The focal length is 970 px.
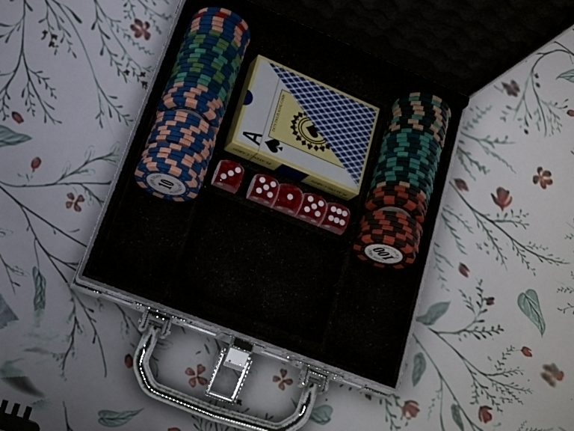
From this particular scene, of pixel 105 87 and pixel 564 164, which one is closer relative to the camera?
pixel 105 87

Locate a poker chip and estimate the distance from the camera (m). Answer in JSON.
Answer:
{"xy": [439, 109], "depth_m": 0.637}

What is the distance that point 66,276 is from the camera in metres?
0.574

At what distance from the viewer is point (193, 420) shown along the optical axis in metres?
0.574

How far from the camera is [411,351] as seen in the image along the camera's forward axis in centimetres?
63.0

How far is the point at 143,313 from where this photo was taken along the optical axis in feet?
1.910

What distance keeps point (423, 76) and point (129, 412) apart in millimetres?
290

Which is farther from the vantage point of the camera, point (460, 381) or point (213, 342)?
point (460, 381)

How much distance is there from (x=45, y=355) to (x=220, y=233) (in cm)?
12.8

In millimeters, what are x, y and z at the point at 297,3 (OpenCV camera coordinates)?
(7, -137, 629)

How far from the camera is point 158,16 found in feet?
2.096

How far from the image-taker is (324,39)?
2.068 feet

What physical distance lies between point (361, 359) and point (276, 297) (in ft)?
0.221

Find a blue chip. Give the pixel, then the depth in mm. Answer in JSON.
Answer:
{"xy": [189, 46], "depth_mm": 600}

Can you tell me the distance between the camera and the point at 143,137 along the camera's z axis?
589 millimetres

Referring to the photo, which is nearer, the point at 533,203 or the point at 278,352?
the point at 278,352

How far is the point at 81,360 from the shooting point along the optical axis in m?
0.564

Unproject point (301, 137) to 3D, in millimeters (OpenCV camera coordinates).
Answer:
(9, -50, 620)

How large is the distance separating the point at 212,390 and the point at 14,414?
0.172 m
